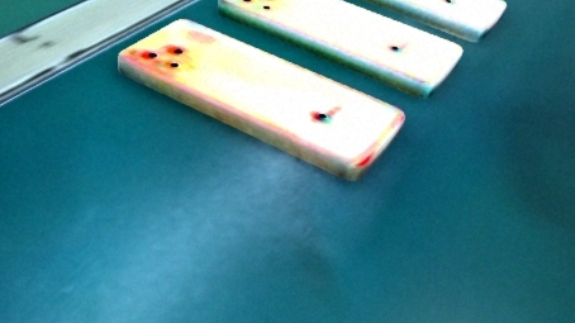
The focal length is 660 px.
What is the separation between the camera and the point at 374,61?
313 millimetres

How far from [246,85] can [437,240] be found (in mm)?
105

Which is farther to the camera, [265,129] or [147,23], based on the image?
[147,23]

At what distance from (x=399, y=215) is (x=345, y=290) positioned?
0.145ft

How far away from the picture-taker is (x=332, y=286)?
8.43 inches

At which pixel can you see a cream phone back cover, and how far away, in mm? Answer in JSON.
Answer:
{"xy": [240, 89], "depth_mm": 282}

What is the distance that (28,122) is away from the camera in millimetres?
260

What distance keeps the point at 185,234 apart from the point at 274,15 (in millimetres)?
152

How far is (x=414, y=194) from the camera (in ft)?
0.836

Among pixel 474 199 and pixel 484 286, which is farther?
pixel 474 199

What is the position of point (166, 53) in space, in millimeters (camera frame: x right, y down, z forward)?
(-54, -48, 296)

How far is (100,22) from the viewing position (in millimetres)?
326

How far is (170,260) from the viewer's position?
0.704 feet

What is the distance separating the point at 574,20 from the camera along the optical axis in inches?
15.59

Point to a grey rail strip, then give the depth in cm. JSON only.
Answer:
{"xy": [65, 44], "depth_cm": 30.6}

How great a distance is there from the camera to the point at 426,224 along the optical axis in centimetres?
24.2

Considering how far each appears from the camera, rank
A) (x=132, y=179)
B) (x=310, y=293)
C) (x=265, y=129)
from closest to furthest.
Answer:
(x=310, y=293) → (x=132, y=179) → (x=265, y=129)

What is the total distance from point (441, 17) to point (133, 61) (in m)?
0.170

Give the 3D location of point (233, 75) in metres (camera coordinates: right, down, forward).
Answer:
(-0.023, -0.037, 0.289)
